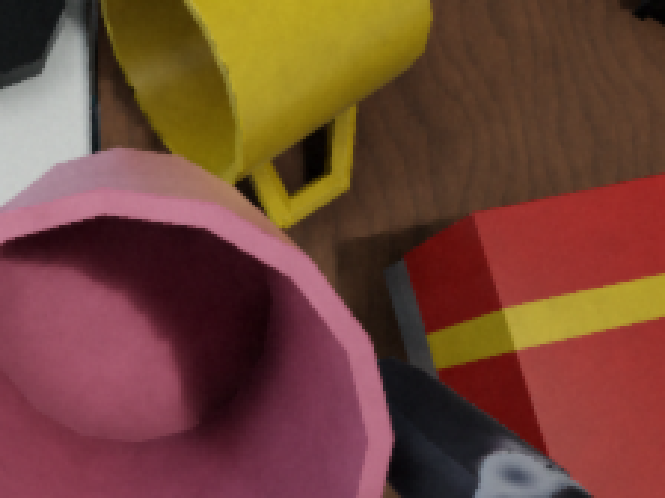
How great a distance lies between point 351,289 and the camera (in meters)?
0.251

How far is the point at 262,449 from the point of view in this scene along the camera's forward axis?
14.8 centimetres

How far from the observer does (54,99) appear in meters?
0.242

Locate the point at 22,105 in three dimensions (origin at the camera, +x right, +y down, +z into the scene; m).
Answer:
(-0.081, -0.037, 0.239)

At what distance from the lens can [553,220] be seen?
0.203 m

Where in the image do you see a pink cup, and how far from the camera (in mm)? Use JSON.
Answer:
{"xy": [138, 345], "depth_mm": 162}

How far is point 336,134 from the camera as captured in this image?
0.240 meters

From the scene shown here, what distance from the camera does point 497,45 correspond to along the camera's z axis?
27.7 cm

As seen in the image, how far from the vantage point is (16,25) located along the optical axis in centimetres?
23.1

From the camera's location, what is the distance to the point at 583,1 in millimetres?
287
